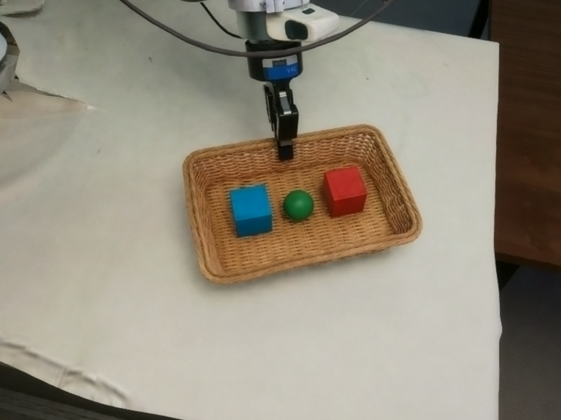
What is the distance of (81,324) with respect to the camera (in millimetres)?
701

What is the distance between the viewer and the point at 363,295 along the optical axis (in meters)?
0.72

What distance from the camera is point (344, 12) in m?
2.26

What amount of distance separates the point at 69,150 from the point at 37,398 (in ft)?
2.10

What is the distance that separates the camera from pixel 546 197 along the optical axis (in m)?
0.84

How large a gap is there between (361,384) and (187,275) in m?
0.27

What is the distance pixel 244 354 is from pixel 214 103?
0.45m

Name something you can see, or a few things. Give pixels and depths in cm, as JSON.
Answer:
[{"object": "red cube", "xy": [344, 194], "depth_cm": 71.7}, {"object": "blue cube", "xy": [255, 208], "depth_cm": 70.5}, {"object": "green ball", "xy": [292, 204], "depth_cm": 71.9}]

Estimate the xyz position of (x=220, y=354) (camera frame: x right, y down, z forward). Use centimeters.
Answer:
(-7.5, 18.2, 67.7)

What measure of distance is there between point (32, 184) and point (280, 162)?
38.3cm

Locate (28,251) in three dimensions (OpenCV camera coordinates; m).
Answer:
(-0.353, 0.057, 0.762)

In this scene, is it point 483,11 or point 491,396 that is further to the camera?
point 483,11

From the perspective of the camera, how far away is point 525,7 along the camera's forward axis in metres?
1.13

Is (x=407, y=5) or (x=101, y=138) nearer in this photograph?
(x=101, y=138)

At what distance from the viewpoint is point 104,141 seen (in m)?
0.87

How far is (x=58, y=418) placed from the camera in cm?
117.9

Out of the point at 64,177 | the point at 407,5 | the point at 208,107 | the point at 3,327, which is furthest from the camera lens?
the point at 407,5

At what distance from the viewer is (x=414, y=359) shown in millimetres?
668
